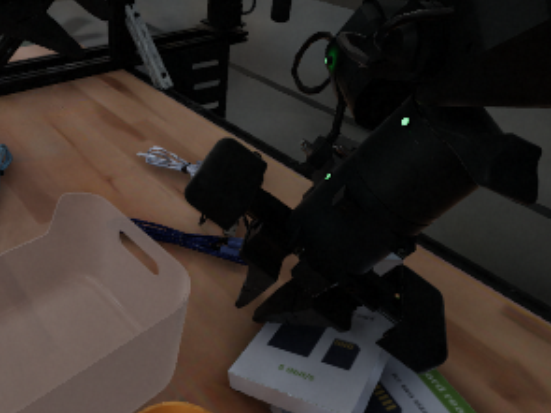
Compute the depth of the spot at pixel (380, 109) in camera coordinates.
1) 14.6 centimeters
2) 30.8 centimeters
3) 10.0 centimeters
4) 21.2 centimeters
2
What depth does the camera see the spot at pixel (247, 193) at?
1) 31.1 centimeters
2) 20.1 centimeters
1
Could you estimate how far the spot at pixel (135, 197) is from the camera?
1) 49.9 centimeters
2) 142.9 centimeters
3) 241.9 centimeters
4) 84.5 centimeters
1
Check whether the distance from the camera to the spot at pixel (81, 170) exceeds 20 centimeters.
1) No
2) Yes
2
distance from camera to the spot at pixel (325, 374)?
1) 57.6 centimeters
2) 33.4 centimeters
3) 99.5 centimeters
2
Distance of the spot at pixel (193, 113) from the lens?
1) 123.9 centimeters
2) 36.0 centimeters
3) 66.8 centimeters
3
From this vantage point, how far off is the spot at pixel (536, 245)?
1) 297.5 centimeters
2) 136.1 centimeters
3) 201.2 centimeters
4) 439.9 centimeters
3
